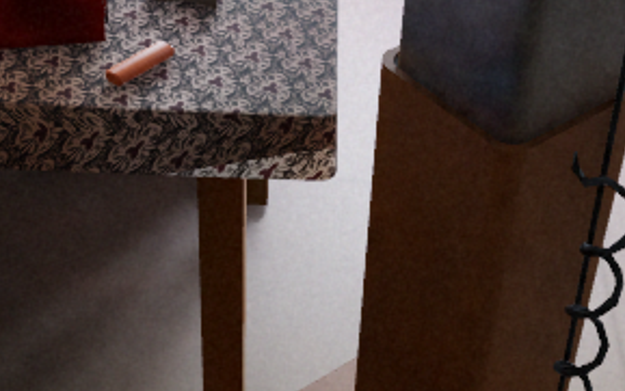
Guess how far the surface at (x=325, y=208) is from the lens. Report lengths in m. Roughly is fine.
2.1 m

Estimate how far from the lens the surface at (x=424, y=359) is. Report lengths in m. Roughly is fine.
1.0 m

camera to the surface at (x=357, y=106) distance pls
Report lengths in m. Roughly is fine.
2.3 m

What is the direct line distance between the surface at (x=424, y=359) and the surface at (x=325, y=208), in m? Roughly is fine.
1.1 m

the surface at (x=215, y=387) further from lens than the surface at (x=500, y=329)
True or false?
True

